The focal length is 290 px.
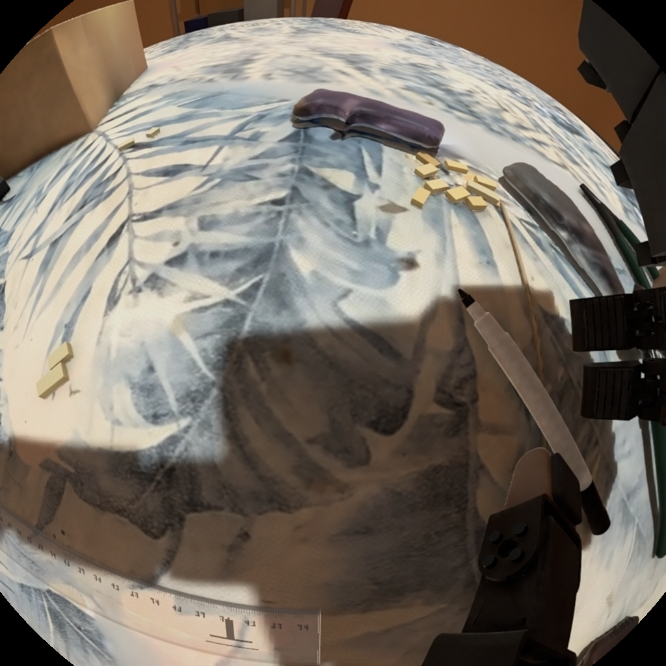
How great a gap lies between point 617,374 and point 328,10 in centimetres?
124.4

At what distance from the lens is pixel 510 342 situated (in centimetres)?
9.7

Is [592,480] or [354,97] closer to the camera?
[592,480]

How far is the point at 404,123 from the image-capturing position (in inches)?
5.56

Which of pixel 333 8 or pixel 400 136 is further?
pixel 333 8

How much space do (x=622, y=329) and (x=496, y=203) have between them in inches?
4.27

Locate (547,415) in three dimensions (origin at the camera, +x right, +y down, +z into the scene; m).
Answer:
(0.084, 0.032, 0.089)

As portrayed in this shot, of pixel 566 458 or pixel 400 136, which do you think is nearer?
pixel 566 458

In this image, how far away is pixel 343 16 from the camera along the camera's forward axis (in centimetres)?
51.5

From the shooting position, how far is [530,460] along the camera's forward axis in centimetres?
8.1

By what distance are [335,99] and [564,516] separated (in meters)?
0.235

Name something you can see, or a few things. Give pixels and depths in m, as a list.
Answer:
- dark grey elongated slab (531, 179): 0.145 m
- clear plastic ruler (191, 624): 0.058 m
- brown cardboard box (82, 122): 0.146 m
- wooden skewer stick (533, 322): 0.116 m
- marker (555, 429): 0.088 m

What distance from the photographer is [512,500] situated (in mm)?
73

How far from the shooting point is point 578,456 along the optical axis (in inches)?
3.27

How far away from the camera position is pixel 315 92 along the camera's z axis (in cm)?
14.8

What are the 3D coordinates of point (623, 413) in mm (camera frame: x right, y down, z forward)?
(117, 32, 72)

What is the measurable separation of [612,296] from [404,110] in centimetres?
15.9

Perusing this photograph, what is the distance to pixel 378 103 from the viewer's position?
0.472 feet
